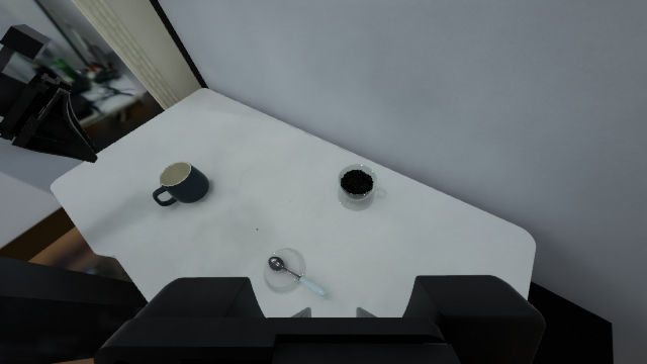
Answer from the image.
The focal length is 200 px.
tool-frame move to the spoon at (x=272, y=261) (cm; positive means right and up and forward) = (-13, -17, +27)
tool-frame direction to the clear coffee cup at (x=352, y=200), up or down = down
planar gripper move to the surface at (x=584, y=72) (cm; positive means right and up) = (+32, +18)
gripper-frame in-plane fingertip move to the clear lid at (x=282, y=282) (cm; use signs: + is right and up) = (-10, -20)
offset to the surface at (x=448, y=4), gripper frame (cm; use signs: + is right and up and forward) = (+16, +28, +25)
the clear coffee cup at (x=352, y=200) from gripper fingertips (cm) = 34
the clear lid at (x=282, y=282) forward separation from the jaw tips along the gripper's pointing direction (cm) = 23
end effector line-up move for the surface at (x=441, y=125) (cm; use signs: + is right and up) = (+23, +11)
